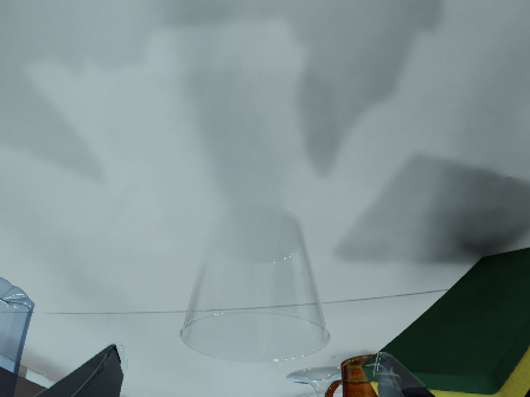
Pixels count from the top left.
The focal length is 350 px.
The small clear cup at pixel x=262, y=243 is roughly 5 centimetres across.
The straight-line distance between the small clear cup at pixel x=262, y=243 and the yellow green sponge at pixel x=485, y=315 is 10 centimetres.
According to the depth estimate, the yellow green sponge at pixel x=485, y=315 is 13 centimetres from the camera.
